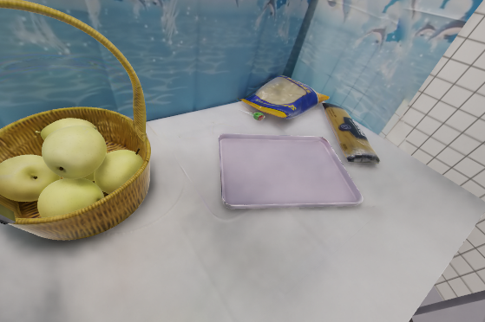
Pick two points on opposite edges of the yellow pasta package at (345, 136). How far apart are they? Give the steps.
True size ≈ 7.4 cm
Edge pixels: (337, 141), (359, 128)
Size in pixels = sqrt((359 - 337)^2 + (141 - 128)^2) = 26 px
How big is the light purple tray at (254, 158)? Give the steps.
True size ≈ 30.0 cm
Edge pixels: (220, 170), (346, 170)
Size in pixels = 346 - 220 = 126 px
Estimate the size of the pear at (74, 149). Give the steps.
True size ≈ 7.6 cm
Edge pixels: (74, 125), (74, 179)
Size in pixels = 179 - 125 = 54 px
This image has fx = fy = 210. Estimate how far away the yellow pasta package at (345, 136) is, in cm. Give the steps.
Depth = focal length * true size / size in pixels = 210 * 7.4 / 26 = 59.8 cm
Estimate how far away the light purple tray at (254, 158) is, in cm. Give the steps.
Depth = focal length * true size / size in pixels = 210 * 30.0 / 126 = 50.0 cm
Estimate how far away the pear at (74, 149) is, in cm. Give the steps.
Depth = focal length * true size / size in pixels = 210 * 7.6 / 54 = 29.6 cm
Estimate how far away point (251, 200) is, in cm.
41.0
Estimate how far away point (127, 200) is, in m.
0.330
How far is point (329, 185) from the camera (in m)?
0.462
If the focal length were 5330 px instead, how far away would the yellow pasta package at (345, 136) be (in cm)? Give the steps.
Depth = focal length * true size / size in pixels = 5330 * 7.4 / 26 = 1517.0 cm
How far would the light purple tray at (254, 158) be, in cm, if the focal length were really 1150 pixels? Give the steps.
Depth = focal length * true size / size in pixels = 1150 * 30.0 / 126 = 273.8 cm
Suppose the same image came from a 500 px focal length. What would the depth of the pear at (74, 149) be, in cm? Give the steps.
Depth = focal length * true size / size in pixels = 500 * 7.6 / 54 = 70.4 cm
